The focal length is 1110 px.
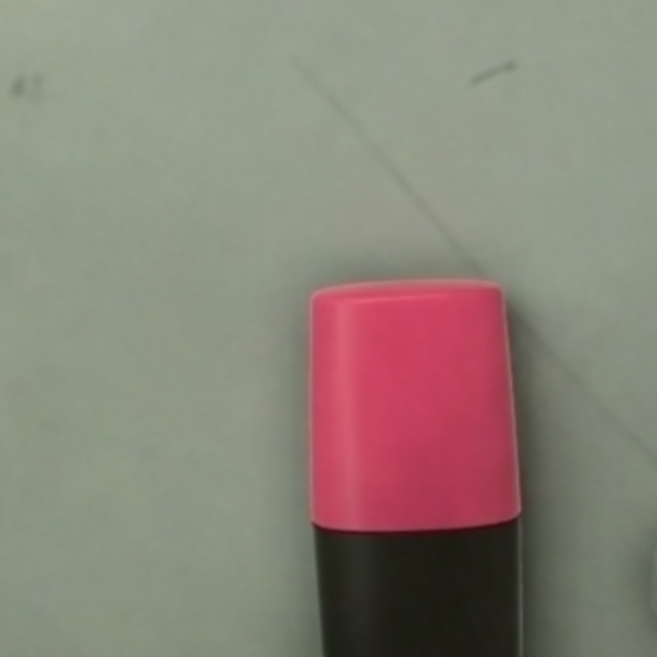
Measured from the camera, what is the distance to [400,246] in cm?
15.5

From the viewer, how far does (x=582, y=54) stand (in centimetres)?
15.1

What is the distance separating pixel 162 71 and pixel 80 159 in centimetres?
1.7

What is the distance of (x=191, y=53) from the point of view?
0.154m

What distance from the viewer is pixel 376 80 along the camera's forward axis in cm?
15.3

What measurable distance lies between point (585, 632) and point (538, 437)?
30 mm

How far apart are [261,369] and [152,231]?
0.024 m

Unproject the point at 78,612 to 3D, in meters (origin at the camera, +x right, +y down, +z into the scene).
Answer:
(-0.037, 0.042, 0.164)

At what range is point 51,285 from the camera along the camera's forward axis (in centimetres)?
15.9

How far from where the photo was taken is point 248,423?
15.9cm

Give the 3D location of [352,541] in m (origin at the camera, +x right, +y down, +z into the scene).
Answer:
(0.003, 0.028, 0.144)

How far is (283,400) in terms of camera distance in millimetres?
159

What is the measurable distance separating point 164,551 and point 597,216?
78mm

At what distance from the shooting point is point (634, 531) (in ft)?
0.518
